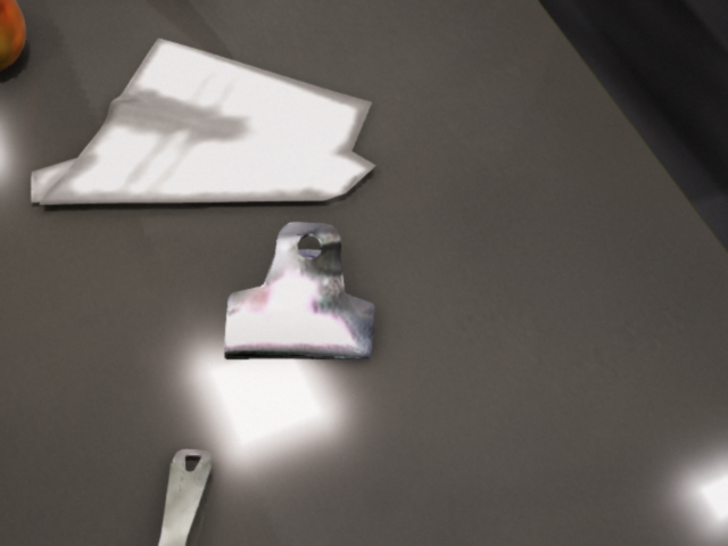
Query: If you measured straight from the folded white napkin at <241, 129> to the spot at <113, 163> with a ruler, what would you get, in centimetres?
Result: about 9.1 cm
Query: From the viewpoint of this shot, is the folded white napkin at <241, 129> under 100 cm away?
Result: yes
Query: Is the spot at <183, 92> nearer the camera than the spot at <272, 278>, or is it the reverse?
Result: the spot at <272, 278>
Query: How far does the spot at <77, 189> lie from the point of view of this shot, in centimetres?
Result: about 64.5 cm
